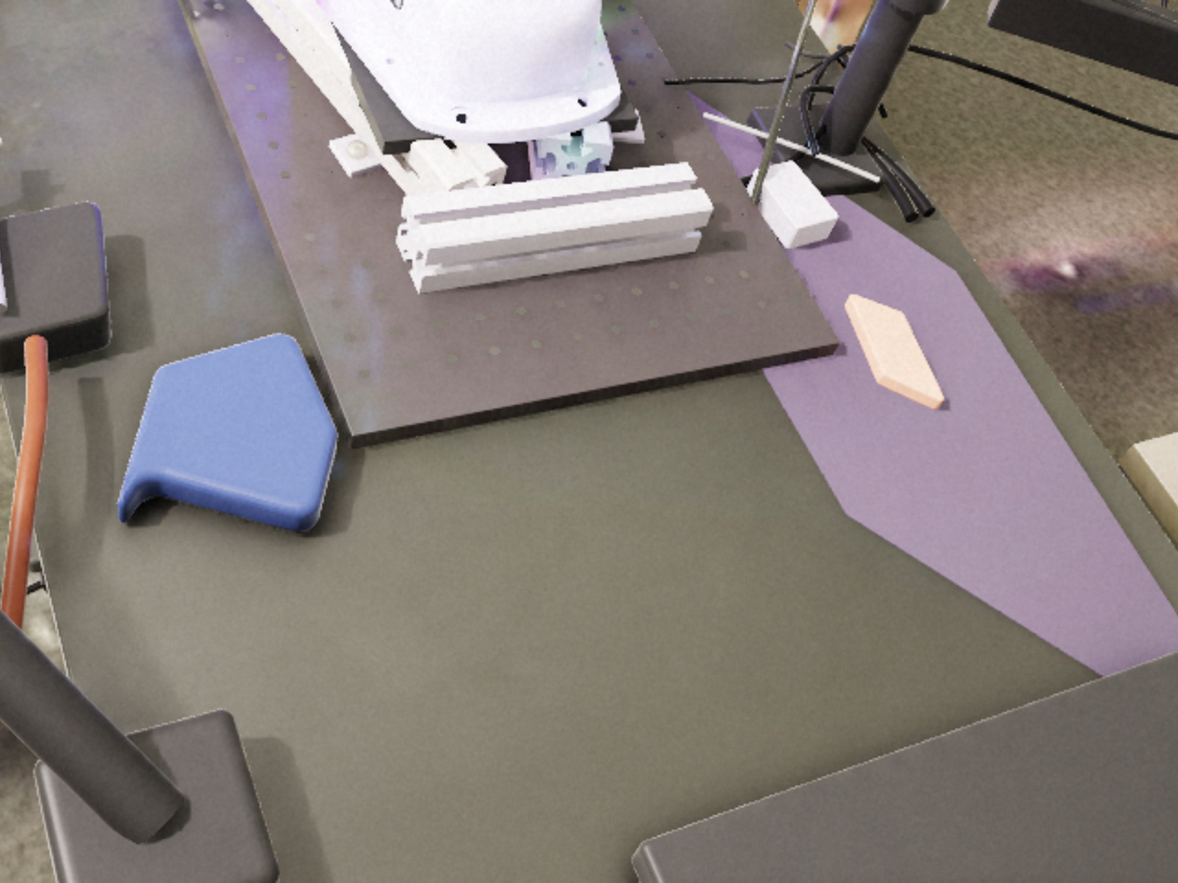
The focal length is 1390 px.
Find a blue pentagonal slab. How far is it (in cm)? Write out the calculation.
Location: (242, 444)
Edges: (140, 424), (338, 435)
Apparent span = sqrt((338 - 140)**2 + (435 - 424)**2) = 198 px
Physical span ~ 9.4 cm
Distance = focal length * physical span / apparent span = 1390 * 9.4 / 198 = 66.0 cm
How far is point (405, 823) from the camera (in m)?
0.61
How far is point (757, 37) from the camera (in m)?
1.03
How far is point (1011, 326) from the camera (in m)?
0.91
